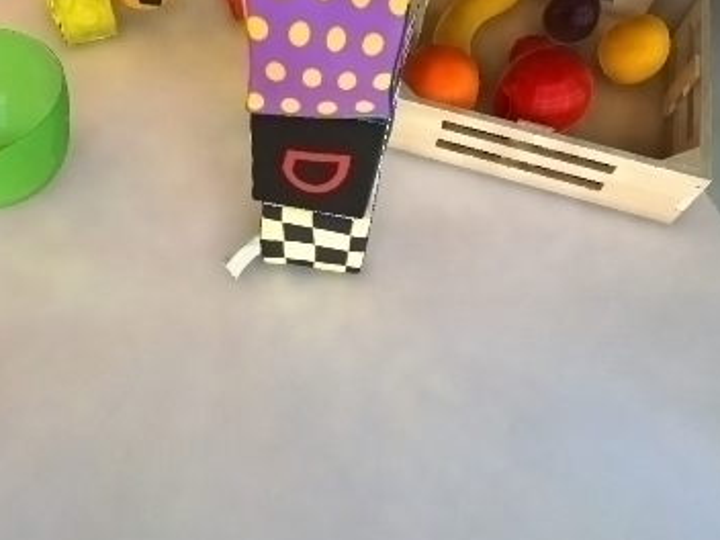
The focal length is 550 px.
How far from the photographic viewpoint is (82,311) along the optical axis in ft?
1.320

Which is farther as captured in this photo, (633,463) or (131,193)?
(131,193)

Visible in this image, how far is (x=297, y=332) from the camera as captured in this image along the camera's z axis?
41.6 centimetres

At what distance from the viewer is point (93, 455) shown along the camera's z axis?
1.131ft

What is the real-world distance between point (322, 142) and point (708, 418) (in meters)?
0.341

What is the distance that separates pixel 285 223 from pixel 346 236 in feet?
0.147

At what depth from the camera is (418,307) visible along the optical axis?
442 mm

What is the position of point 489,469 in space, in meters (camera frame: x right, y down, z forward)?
(0.086, 0.138, 0.376)

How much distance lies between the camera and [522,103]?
0.506m

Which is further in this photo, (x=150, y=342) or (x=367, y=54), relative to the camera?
(x=150, y=342)

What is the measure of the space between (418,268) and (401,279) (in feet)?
0.058

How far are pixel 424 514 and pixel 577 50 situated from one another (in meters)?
0.517

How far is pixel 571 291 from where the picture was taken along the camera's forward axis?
469 millimetres

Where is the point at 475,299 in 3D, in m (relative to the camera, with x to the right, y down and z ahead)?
(0.089, 0.026, 0.453)

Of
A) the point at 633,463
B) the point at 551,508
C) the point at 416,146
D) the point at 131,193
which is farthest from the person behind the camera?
the point at 416,146

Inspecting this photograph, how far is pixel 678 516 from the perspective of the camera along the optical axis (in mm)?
376

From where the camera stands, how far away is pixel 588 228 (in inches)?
20.06
